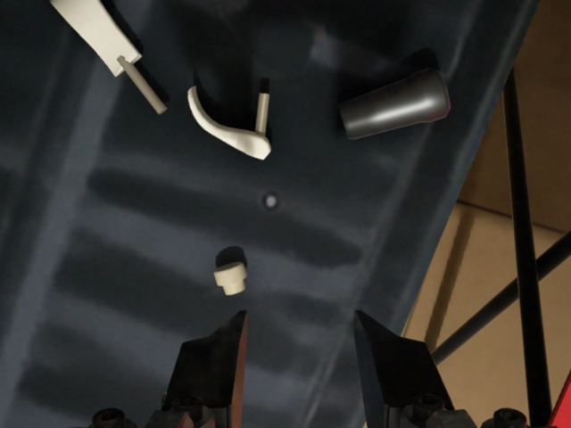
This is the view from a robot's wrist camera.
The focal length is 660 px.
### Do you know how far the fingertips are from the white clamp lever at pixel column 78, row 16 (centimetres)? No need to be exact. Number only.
14

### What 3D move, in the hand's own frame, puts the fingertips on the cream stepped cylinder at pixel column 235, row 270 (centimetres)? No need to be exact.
left by 2, down by 1, forward by 7

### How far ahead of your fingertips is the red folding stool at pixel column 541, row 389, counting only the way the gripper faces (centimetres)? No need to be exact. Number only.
25

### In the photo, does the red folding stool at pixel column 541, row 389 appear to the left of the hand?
no

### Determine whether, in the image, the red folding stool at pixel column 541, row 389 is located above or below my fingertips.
below

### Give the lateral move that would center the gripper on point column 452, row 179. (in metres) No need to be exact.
right by 0.06

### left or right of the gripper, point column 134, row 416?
left

